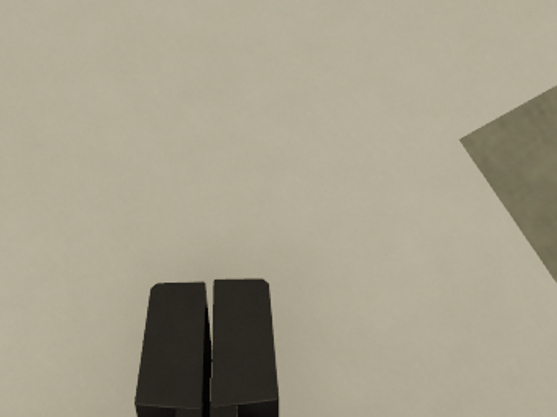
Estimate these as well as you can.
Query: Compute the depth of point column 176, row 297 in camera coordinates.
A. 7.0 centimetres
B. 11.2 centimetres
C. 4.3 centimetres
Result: B
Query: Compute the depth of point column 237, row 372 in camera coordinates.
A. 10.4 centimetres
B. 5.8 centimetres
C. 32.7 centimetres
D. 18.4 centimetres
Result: A
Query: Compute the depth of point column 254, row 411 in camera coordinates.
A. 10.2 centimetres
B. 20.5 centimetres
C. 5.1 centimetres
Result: A
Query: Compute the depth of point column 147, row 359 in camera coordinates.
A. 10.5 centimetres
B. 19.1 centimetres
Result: A
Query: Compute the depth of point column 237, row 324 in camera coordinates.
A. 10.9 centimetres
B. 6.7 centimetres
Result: A
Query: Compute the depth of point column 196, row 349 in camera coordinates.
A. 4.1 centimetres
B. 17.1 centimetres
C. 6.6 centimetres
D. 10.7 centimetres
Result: D
